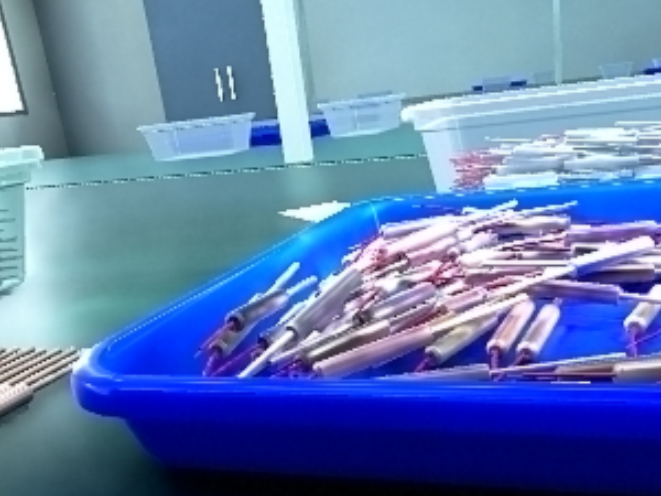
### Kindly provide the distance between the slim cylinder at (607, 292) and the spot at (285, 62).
Around 31 inches.

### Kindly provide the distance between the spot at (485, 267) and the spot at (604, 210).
Around 4 inches.

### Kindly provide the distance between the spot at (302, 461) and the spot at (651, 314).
Around 5 inches.

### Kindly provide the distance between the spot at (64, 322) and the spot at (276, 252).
Around 4 inches.

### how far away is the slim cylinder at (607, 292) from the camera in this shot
It's 8 inches away.

